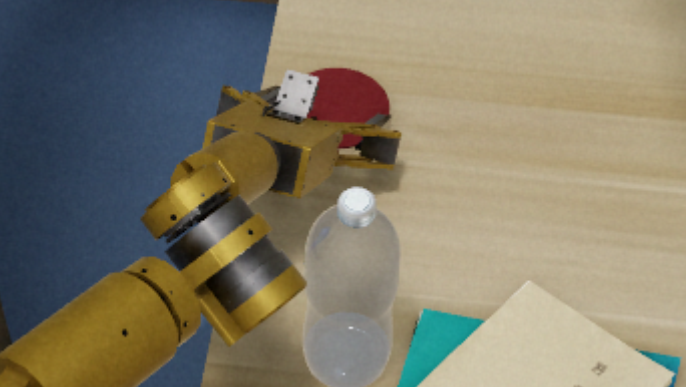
How much is the distance from the spot at <588, 199> to the clear water bottle located at <335, 317>? In centimeters, please.
31 centimetres
Compute the norm of the vector from the spot at <219, 311> to the spot at <279, 31>. In centimeters, please.
50 centimetres
Estimate the camera's range to the clear water bottle located at <335, 317>. In centimeters, please.
117 centimetres
How far away from the viewer does the spot at <253, 369> sit? In centimeters, please.
127 centimetres
When you look at this photo, can you tell me which of the two, the spot at <219, 311> or the spot at <327, 195>, is positioned farther away from the camera that took it?
the spot at <327, 195>
